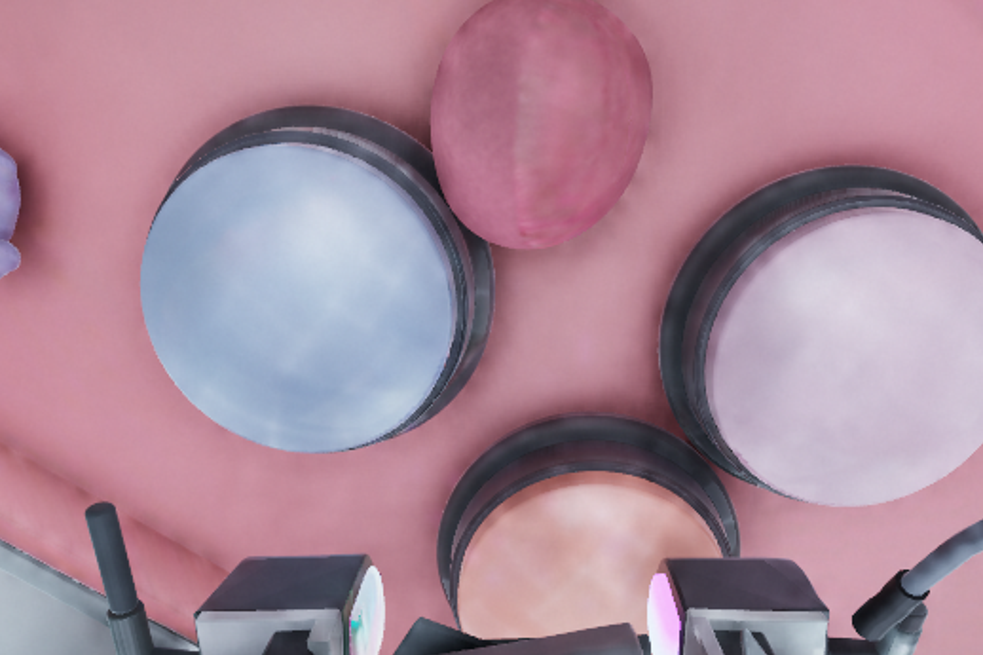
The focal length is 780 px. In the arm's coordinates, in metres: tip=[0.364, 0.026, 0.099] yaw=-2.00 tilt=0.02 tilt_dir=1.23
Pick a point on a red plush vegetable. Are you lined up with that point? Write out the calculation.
Red plush vegetable: pixel (532, 168)
Going straight down, the gripper lands at: (517, 534)
Error right in the picture ≈ 0.003 m
Error up in the picture ≈ 0.088 m
Picture right, in the arm's axes = (cos(yaw), sin(yaw)) = (cos(-2.00), sin(-2.00)) = (-0.416, -0.909)
Picture up, in the arm's axes = (-sin(yaw), cos(yaw)) = (0.909, -0.416)
Move = error right × picture right + error up × picture up = 0.003 × (-0.416, -0.909) + 0.088 × (0.909, -0.416) = (0.079, -0.039) m
Goal = tip + move = (0.364, 0.026) + (0.079, -0.039) = (0.443, -0.013) m
Distance to move = √(0.079² + (-0.039)²) = 0.088 m
Lined up (within 0.02 m)? 0.088 ≥ 0.02, so no
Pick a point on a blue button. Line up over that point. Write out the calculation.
Blue button: pixel (315, 336)
Going straight down, the gripper lands at: (517, 534)
Error right in the picture ≈ -0.044 m
Error up in the picture ≈ 0.053 m
Picture right, in the arm's axes = (cos(yaw), sin(yaw)) = (cos(-2.00), sin(-2.00)) = (-0.416, -0.909)
Picture up, in the arm's axes = (-sin(yaw), cos(yaw)) = (0.909, -0.416)
Move = error right × picture right + error up × picture up = -0.044 × (-0.416, -0.909) + 0.053 × (0.909, -0.416) = (0.066, 0.018) m
Goal = tip + move = (0.364, 0.026) + (0.066, 0.018) = (0.430, 0.044) m
Distance to move = √(0.066² + 0.018²) = 0.068 m
Lined up before moving (within 0.02 m)? 0.068 ≥ 0.02, so no
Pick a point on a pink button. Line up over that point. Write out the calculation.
Pink button: pixel (849, 371)
Going straight down, the gripper lands at: (517, 534)
Error right in the picture ≈ 0.075 m
Error up in the picture ≈ 0.045 m
Picture right, in the arm's axes = (cos(yaw), sin(yaw)) = (cos(-2.00), sin(-2.00)) = (-0.416, -0.909)
Picture up, in the arm's axes = (-sin(yaw), cos(yaw)) = (0.909, -0.416)
Move = error right × picture right + error up × picture up = 0.075 × (-0.416, -0.909) + 0.045 × (0.909, -0.416) = (0.010, -0.087) m
Goal = tip + move = (0.364, 0.026) + (0.010, -0.087) = (0.374, -0.061) m
Distance to move = √(0.010² + (-0.087)²) = 0.088 m
Lined up before moving (within 0.02 m)? 0.088 ≥ 0.02, so no
